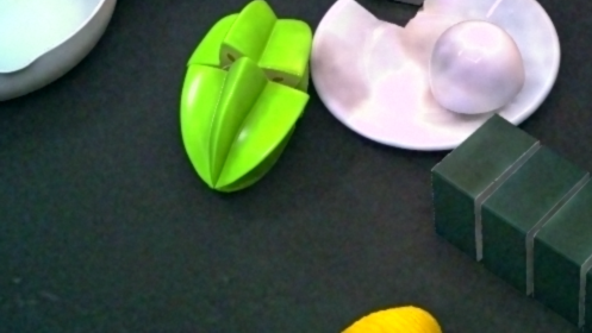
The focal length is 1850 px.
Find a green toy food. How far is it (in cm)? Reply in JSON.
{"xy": [229, 152], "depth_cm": 69.6}
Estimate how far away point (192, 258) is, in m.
0.696
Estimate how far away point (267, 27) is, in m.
0.715
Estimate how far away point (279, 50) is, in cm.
71.0
